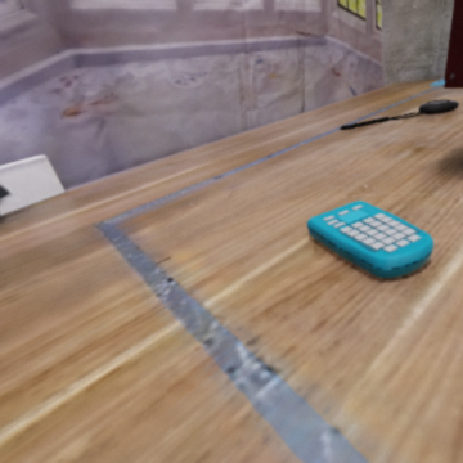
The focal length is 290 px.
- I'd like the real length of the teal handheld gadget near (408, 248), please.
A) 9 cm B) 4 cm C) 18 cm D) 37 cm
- A
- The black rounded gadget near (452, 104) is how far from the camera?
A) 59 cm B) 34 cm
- A
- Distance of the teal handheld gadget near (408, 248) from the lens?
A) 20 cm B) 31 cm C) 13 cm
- A
